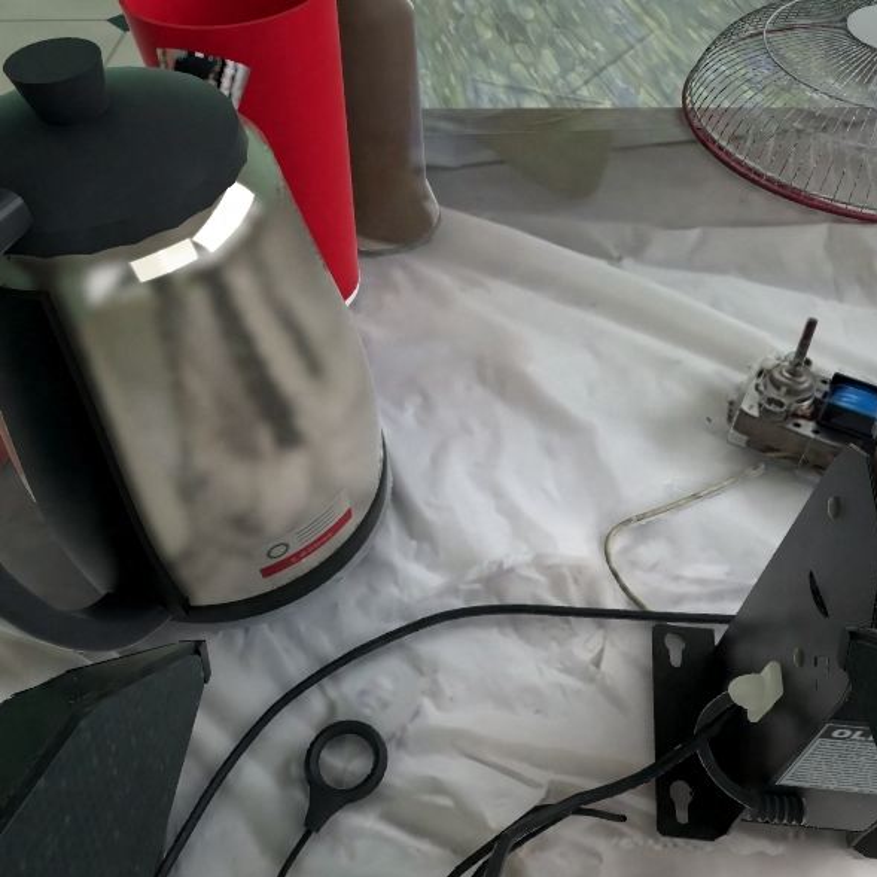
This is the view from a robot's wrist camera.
Prompt: Is the black power cord at column 206, row 798 at a distance of less than 600 millimetres from the tips of the gripper fingers? (yes/no)
Response: Yes.

Prompt: In the wrist image, what vertical offset does the steel kettle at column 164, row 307 have from the end effector's pointing axis, in millimeters? Write numbers in words.
Response: Up by ten millimetres.

Prompt: Gripper needs to face the black pull cord at column 325, row 806. What's the shift across and up/down, in millimeters? Write numbers in words.
Response: Left by seventy-one millimetres / down by two hundred six millimetres.

